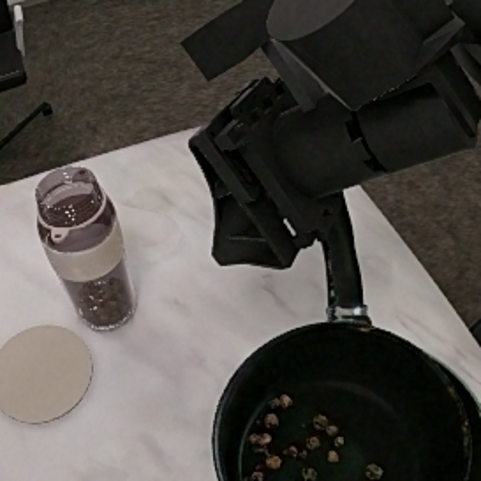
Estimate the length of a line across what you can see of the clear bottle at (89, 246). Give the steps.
Actual size: about 7.8 cm
Opposite edges: (47, 258), (123, 238)
Size in pixels = sqrt((123 - 47)^2 + (258 - 238)^2) = 79 px
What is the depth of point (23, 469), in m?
0.48
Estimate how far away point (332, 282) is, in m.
0.41
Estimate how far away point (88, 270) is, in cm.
48.8
